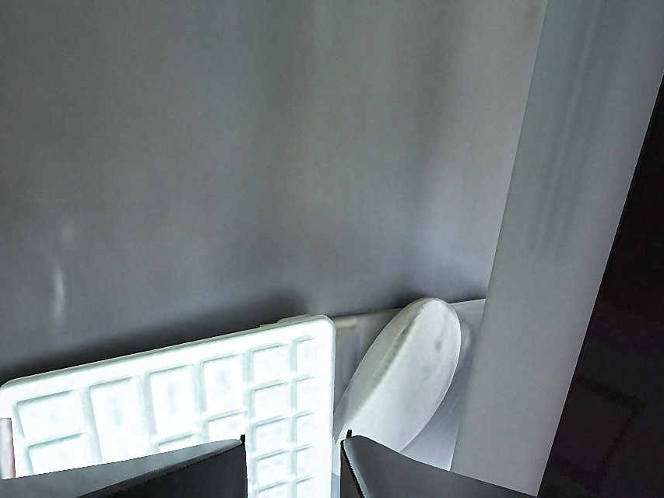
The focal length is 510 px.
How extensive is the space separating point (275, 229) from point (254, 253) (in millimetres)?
13

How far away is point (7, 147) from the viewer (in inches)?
6.05

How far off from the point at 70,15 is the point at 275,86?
7.0cm

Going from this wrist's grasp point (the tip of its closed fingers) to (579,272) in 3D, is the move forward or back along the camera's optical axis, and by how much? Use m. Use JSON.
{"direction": "forward", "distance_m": 0.072}

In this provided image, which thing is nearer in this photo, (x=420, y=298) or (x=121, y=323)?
(x=121, y=323)

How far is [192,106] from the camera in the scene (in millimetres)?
179

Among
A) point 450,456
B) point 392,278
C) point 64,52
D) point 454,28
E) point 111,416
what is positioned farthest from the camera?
point 450,456

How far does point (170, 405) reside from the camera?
19.7 centimetres

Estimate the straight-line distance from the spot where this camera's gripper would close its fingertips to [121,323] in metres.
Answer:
0.120

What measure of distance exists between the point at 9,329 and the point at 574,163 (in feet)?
0.634

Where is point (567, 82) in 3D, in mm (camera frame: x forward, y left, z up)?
(163, -75, 53)

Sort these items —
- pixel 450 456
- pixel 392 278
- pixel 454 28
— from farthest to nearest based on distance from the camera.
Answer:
pixel 450 456
pixel 392 278
pixel 454 28

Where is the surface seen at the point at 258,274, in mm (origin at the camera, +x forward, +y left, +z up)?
(220, 31, -11)

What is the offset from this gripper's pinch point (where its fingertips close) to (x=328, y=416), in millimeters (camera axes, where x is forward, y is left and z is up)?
(141, -6, -36)

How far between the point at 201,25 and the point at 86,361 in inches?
4.97

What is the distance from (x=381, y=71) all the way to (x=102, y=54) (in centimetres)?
11.1

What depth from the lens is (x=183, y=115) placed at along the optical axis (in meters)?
0.179

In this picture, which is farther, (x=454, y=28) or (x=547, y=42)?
(x=454, y=28)

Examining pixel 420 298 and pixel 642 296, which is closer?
pixel 642 296

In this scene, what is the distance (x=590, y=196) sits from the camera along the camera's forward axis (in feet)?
0.535

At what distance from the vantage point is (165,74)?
171 mm

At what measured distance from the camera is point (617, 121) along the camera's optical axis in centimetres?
15.3

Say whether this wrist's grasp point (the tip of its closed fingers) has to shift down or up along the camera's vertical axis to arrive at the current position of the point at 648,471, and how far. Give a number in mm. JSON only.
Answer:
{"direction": "down", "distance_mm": 29}

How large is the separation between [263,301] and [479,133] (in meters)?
0.141

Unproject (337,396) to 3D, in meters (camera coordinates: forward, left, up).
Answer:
(0.270, -0.003, -0.078)

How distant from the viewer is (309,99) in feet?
0.668

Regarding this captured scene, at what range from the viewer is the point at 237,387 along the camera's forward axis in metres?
0.208
